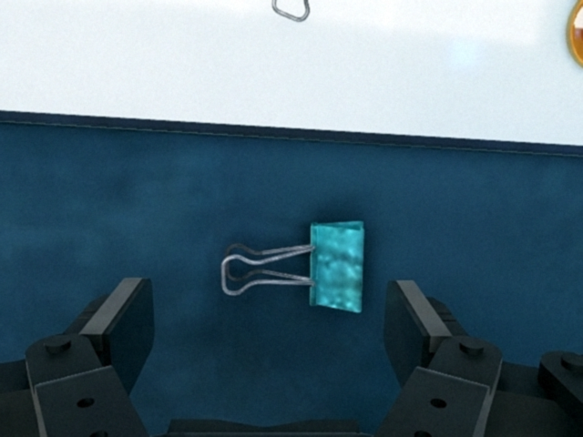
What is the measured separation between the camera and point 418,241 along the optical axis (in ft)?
0.653

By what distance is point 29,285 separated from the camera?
0.655ft

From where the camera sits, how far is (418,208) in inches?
7.71

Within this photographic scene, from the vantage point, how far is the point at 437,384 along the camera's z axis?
0.084 metres

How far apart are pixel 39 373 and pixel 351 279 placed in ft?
0.382

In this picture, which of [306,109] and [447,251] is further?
[447,251]

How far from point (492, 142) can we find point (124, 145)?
0.437 ft

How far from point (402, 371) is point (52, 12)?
0.516 feet

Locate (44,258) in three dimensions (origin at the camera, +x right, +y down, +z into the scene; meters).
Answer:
(-0.095, 0.015, 0.197)

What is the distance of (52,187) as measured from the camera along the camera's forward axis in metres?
0.191

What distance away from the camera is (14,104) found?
0.177 m

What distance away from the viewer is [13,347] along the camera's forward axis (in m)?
0.206

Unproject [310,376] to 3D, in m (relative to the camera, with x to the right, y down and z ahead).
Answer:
(0.008, 0.065, 0.212)

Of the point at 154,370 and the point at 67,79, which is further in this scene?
the point at 154,370

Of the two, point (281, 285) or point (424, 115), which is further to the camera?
point (281, 285)

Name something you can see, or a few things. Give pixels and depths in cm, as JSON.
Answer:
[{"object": "teal binder clip", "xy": [327, 267], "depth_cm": 19.2}, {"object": "wire loop handle", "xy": [291, 17], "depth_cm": 17.1}]

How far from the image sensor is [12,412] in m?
0.098

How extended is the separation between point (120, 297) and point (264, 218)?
7.6 cm
